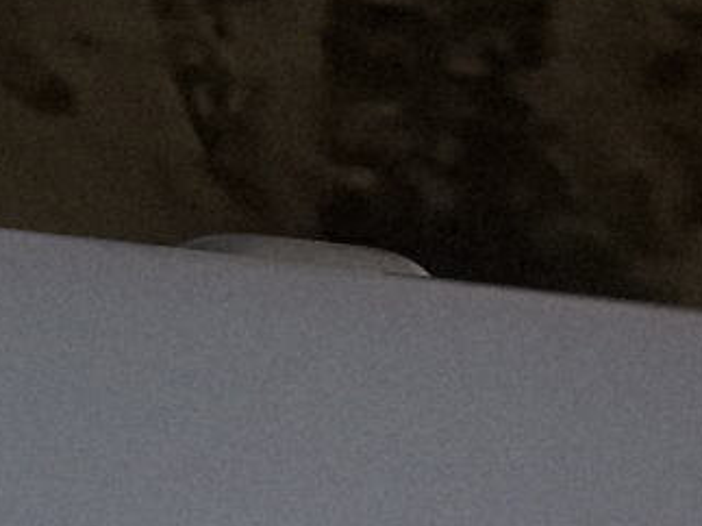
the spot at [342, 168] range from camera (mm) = 263
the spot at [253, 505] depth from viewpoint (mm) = 153
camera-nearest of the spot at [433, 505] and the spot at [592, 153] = spot at [433, 505]
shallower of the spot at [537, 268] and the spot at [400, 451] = spot at [400, 451]
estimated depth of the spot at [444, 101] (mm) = 250
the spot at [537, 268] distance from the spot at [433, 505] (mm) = 121
